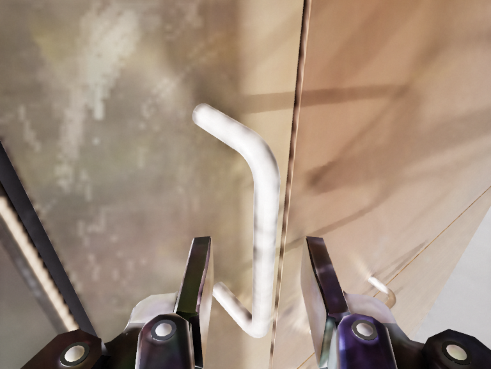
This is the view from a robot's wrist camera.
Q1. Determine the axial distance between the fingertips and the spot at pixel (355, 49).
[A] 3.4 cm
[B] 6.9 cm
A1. [B]

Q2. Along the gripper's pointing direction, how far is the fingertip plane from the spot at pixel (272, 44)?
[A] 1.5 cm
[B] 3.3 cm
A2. [B]

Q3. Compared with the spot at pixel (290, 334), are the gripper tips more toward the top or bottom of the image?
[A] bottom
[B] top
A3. [B]

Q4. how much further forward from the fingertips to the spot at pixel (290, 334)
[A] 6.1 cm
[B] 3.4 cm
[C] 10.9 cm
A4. [C]

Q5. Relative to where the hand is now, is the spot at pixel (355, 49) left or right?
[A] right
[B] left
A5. [A]

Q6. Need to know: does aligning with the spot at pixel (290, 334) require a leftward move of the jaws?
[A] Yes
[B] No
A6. [B]

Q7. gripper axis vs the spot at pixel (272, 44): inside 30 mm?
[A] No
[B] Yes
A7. [A]

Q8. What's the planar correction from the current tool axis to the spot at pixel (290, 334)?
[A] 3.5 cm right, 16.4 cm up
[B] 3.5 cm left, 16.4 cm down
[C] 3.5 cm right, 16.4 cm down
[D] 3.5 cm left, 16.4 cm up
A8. [C]

